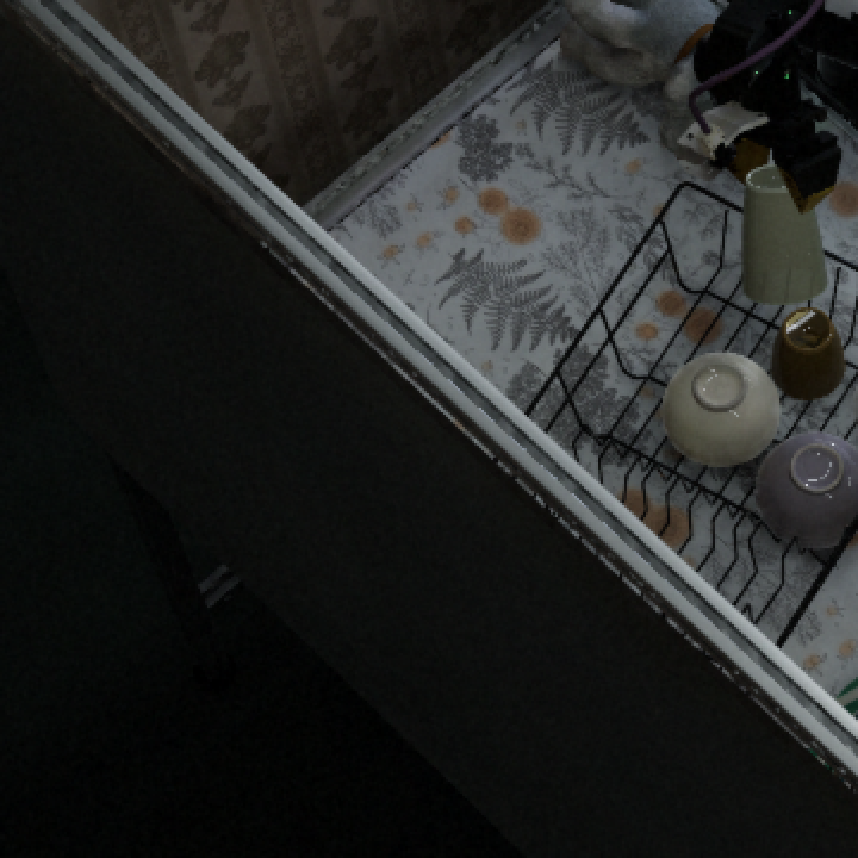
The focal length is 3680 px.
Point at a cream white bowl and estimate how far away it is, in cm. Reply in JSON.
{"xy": [740, 418], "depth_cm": 352.5}
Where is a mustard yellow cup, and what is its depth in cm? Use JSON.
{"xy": [821, 370], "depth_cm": 355.0}
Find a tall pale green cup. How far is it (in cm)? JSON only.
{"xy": [782, 275], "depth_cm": 342.5}
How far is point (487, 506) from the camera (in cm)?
264.2
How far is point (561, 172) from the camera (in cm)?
373.9
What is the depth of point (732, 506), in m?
3.55
